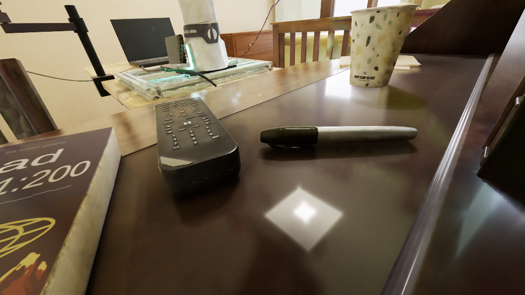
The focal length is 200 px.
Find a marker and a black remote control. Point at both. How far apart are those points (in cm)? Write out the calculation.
Marker: at (325, 138), depth ≈ 17.4 cm
Black remote control: at (187, 158), depth ≈ 13.5 cm
Gap across the image ≈ 10.6 cm
Depth gap = 17.4 - 13.5 = 3.9 cm
Distance = √(gap across the image² + depth gap²) = √(10.6² + 3.9²) = 11.3 cm
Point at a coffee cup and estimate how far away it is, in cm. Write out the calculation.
Position in the image: (370, 54)
Opposite edges: (384, 6), (384, 86)
Apparent span = 86 - 6 = 80 px
True span ≈ 11.3 cm
Depth = focal length × true span / apparent span = 200 × 11.3 / 80 = 28.2 cm
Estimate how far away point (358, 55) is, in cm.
31.7
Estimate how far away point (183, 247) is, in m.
0.109
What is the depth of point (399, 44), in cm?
29.4
